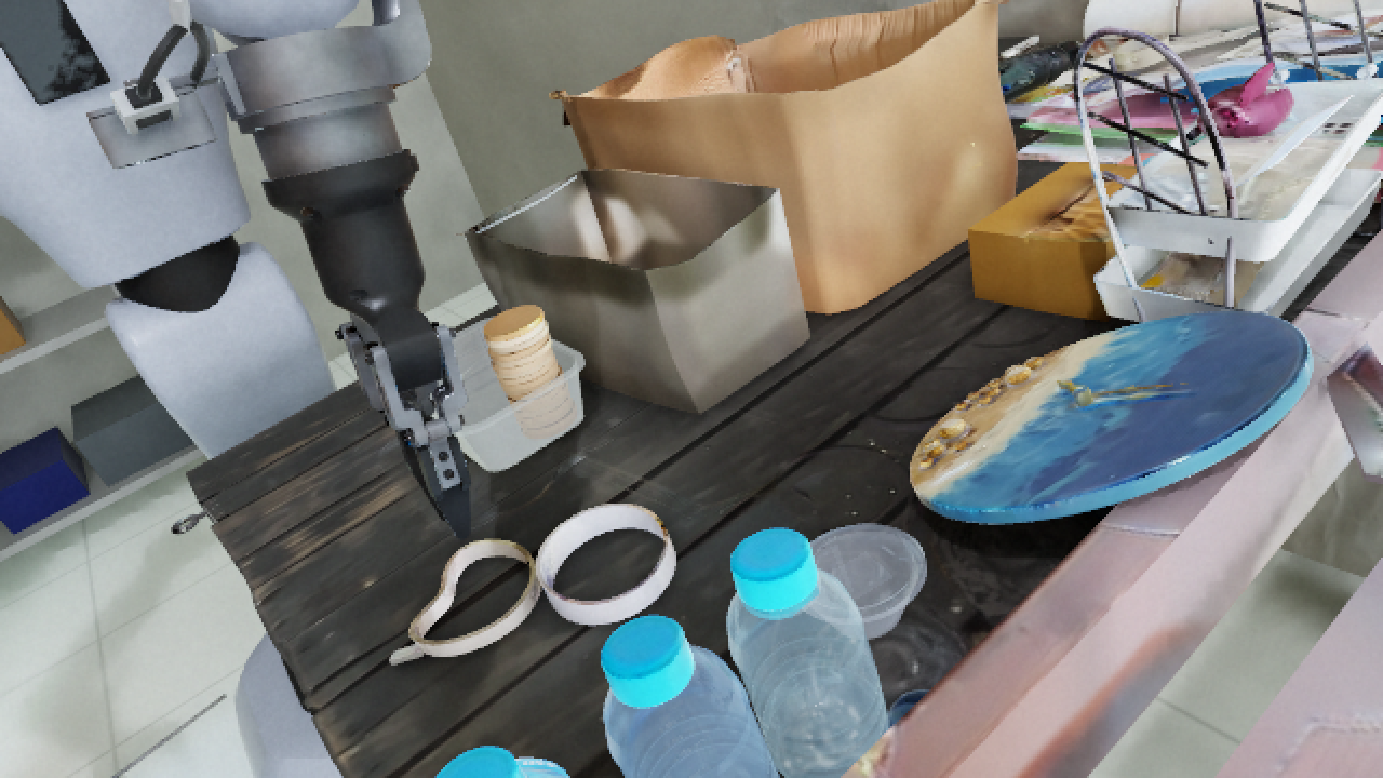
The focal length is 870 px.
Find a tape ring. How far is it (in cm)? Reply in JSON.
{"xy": [575, 537], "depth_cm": 56.1}
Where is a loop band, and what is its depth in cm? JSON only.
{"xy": [461, 556], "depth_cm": 57.4}
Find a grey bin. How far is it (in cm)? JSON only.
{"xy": [699, 264], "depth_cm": 60.3}
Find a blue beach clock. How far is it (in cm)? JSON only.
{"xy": [1133, 431], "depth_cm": 41.1}
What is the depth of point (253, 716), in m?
1.18
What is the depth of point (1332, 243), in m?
0.54
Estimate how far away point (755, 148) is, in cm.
69.0
